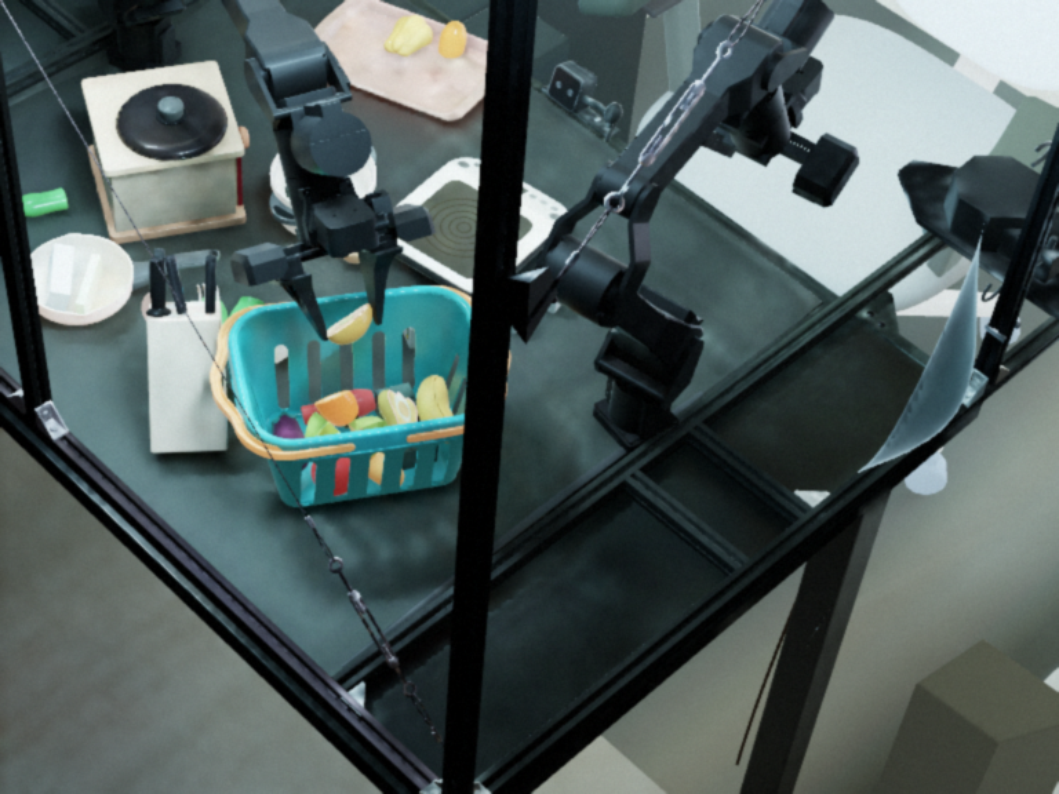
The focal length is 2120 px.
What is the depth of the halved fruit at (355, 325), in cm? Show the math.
Actual span ≈ 4.9 cm
Edges: (331, 341), (372, 314)
Span in pixels = √((372 − 331)² + (341 − 314)²) = 49 px
Distance from the camera = focal length × actual span ÷ span in pixels = 2120 × 4.9 ÷ 49 = 212.0 cm
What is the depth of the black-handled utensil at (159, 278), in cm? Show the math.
Actual span ≈ 5.6 cm
Edges: (159, 258), (159, 316)
Span in pixels = 316 − 258 = 58 px
Distance from the camera = focal length × actual span ÷ span in pixels = 2120 × 5.6 ÷ 58 = 204.7 cm
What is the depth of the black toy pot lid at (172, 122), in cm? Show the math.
Actual span ≈ 11.6 cm
Edges: (115, 122), (227, 122)
Span in pixels = 227 − 115 = 112 px
Distance from the camera = focal length × actual span ÷ span in pixels = 2120 × 11.6 ÷ 112 = 219.6 cm
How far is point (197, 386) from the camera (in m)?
2.039
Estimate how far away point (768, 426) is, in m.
2.166
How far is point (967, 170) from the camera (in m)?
2.322
